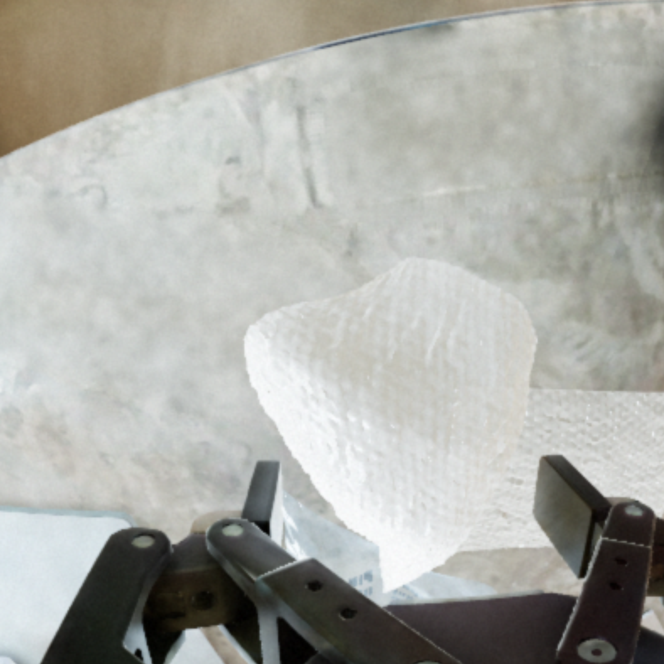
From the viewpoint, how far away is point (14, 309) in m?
0.186

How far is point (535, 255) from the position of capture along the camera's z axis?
0.188m

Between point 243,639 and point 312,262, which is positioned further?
point 312,262

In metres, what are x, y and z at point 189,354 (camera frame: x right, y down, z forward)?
(-0.051, 0.008, 0.196)

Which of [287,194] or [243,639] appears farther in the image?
[287,194]

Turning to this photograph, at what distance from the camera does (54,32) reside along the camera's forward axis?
0.615 m

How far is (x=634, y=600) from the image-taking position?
0.252 ft

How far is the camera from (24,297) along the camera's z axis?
0.185 m

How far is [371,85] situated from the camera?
16.5 cm

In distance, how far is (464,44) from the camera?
0.161m

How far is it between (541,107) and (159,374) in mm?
164

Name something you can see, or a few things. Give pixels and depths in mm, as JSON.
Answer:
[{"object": "bubble wrap", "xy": [351, 400], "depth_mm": 138}]

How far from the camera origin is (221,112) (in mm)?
166

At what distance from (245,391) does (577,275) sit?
0.423ft

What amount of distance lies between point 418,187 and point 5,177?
0.143 m

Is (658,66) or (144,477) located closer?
(658,66)

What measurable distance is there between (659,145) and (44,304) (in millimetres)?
232

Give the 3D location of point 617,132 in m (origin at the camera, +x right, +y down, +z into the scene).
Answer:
(0.100, -0.071, 0.172)
